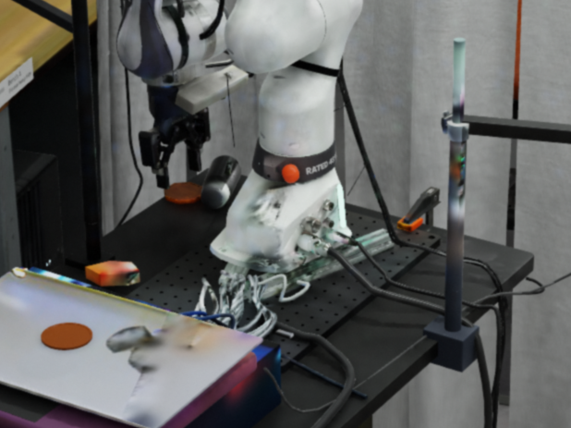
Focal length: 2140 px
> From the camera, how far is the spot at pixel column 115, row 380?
About 2.67 m
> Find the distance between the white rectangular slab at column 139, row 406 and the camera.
About 2.61 m
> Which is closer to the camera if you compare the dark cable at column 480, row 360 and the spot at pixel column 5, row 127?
The dark cable at column 480, row 360
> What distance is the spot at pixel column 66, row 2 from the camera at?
About 4.44 m
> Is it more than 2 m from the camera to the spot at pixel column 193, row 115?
Yes
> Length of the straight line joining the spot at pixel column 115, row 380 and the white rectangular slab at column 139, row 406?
About 0.07 m
